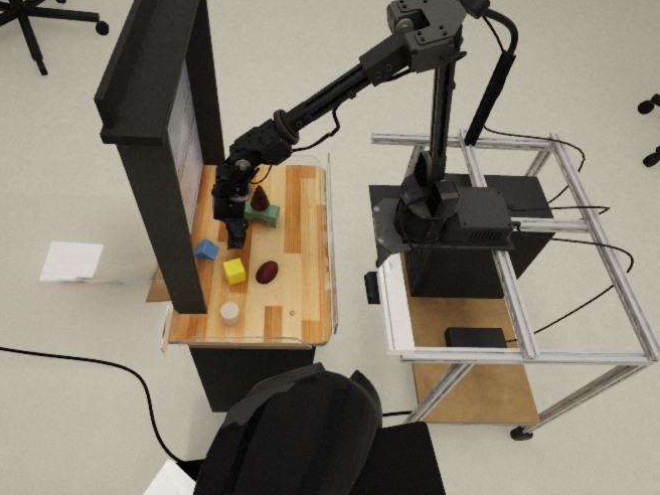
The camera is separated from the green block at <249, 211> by 816 millimeters.
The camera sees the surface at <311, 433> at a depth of 528 millimeters.
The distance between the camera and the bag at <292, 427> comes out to 524 millimeters.
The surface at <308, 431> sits 526 millimeters from the camera.
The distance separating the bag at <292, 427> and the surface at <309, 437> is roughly 24 millimeters.
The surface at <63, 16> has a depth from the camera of 1982 millimeters.
